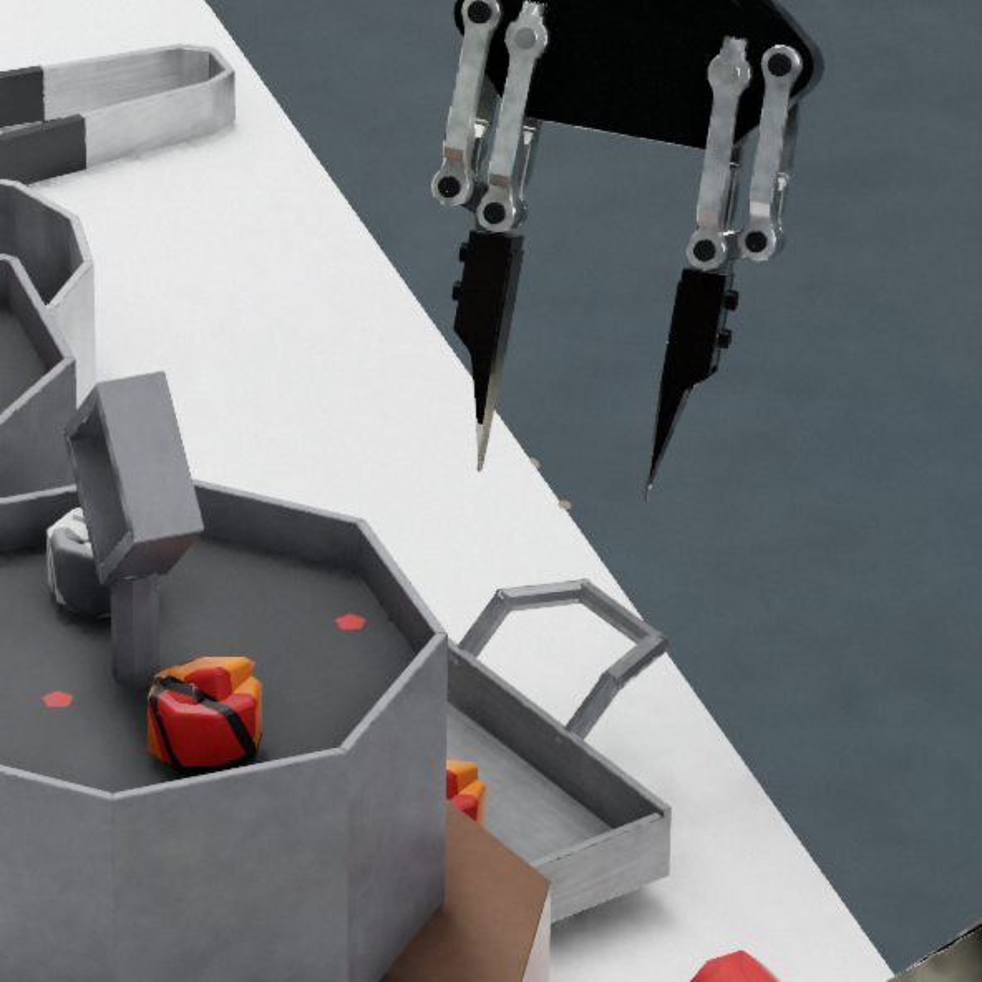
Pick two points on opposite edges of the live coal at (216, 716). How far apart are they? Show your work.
Physical size ≈ 2.5 cm
Edges: (148, 716), (261, 716)
Apparent size = 261 - 148 = 113 px
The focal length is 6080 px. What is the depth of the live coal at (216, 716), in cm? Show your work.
Depth = focal length × physical size / apparent size = 6080 × 2.5 / 113 = 134.5 cm
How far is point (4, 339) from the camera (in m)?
1.523
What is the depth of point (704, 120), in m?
1.533
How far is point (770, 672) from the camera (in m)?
2.999
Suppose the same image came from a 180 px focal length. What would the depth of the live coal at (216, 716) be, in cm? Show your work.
Depth = focal length × physical size / apparent size = 180 × 2.5 / 113 = 4.0 cm
